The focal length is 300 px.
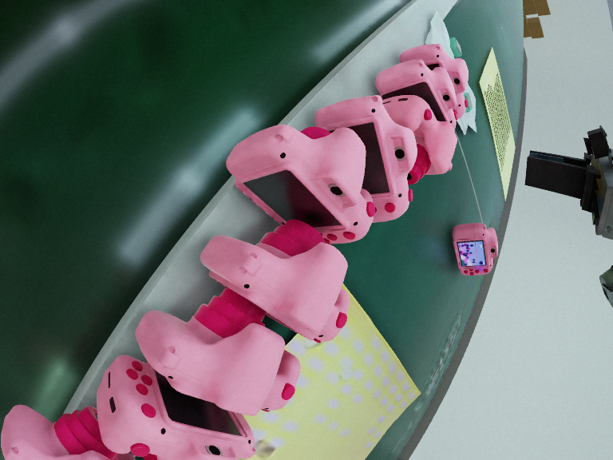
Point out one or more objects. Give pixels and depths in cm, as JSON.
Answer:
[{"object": "yellow sheet", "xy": [505, 130], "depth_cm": 53.5}]

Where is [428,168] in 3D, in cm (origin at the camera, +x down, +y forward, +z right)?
(-4.6, 21.5, 9.3)

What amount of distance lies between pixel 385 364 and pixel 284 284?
0.624ft

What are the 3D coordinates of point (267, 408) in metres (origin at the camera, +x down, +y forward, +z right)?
(0.085, 0.126, -0.018)

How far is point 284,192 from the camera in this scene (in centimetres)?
14.4

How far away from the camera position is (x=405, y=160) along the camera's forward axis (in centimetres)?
16.3

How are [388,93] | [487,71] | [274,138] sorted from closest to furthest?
1. [274,138]
2. [388,93]
3. [487,71]

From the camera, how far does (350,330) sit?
8.53 inches

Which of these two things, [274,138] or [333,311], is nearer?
[274,138]

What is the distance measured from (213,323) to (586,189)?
0.307 meters

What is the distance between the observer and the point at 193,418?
11.0cm

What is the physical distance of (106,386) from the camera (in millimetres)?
99

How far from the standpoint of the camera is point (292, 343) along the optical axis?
0.618ft

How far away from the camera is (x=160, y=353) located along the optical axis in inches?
3.79

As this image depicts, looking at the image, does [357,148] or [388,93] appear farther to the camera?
[388,93]

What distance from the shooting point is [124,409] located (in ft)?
0.283

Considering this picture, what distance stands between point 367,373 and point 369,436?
4.30 inches

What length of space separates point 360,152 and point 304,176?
3.3cm
